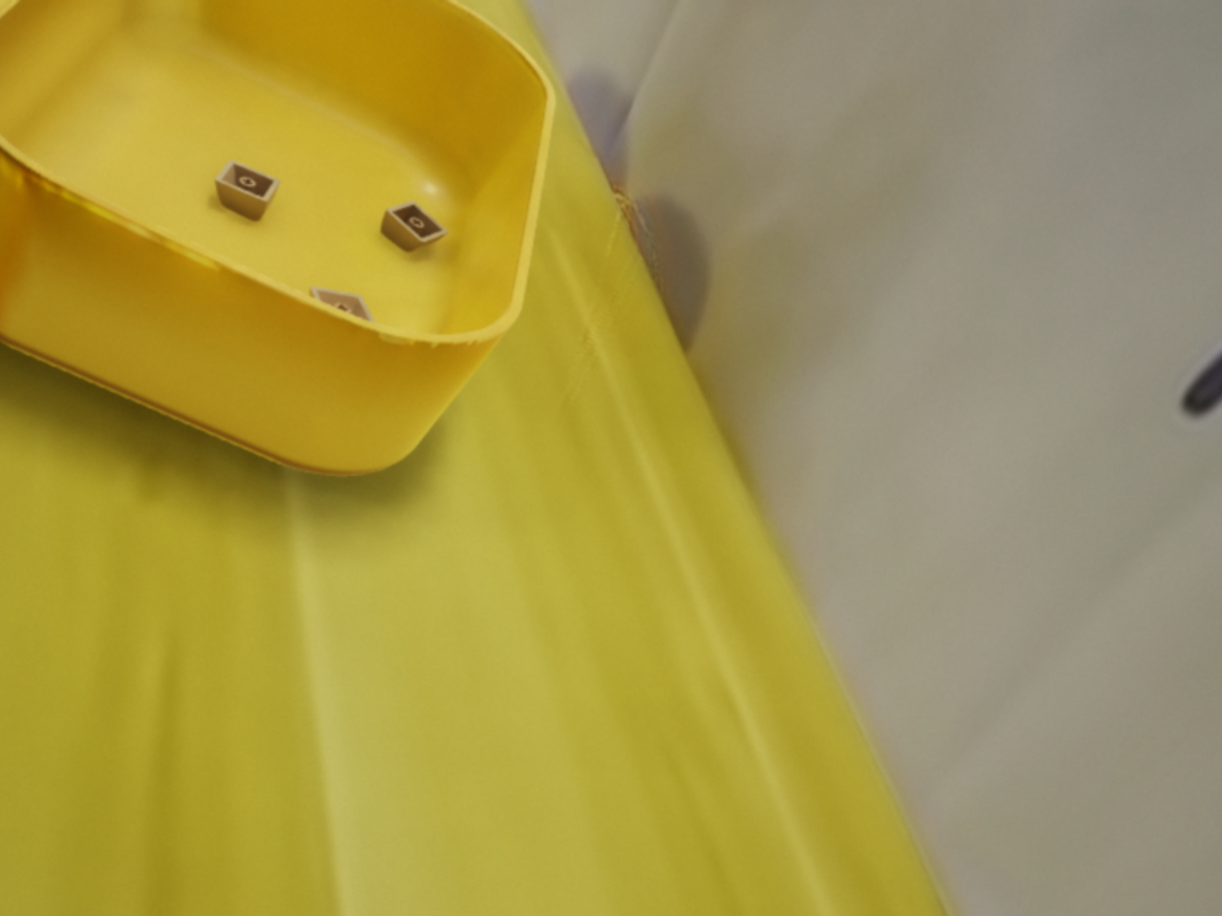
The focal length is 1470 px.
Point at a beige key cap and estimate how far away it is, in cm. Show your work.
Pixel: (231, 188)
Edge pixels: (214, 178), (272, 202)
Apparent size = sqrt((272 - 214)^2 + (202 - 178)^2) = 63 px
True size ≈ 2.0 cm
Depth = focal length * true size / apparent size = 1470 * 2.0 / 63 = 46.7 cm
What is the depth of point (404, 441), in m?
0.402
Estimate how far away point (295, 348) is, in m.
0.363
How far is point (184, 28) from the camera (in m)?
0.546
